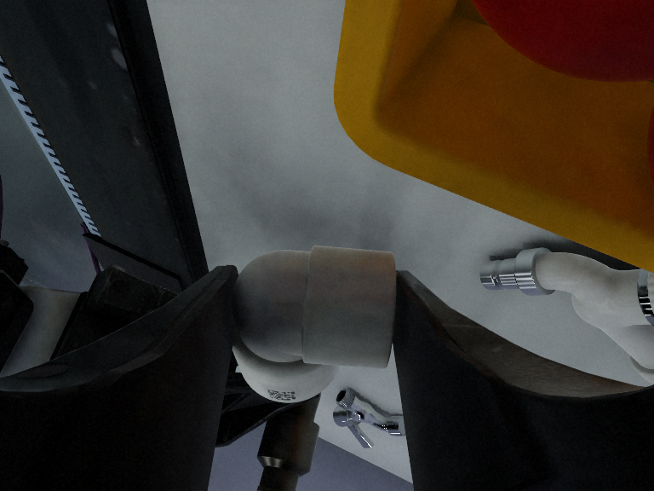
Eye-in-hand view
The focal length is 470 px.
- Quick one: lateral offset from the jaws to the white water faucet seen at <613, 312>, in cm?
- right 13.4cm
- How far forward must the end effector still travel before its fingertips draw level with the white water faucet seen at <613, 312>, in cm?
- about 2.0cm
